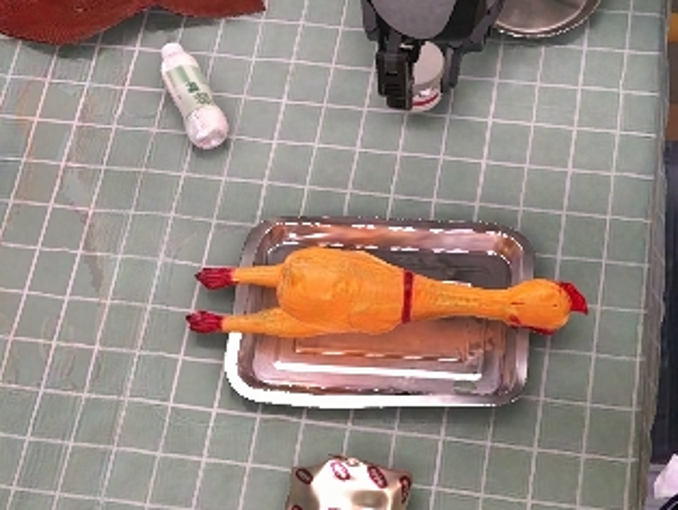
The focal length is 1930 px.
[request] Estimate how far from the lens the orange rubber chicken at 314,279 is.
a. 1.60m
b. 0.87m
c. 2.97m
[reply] a
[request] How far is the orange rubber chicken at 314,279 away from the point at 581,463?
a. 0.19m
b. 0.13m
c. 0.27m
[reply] c
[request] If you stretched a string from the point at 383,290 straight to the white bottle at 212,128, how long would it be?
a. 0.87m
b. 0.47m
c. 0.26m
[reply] c
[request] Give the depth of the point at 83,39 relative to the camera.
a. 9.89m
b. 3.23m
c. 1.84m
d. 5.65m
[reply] c
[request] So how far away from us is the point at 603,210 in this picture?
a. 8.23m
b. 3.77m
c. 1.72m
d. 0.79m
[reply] c
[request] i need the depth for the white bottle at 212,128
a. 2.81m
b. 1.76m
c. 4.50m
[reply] b
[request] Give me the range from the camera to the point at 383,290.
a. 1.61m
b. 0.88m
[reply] a
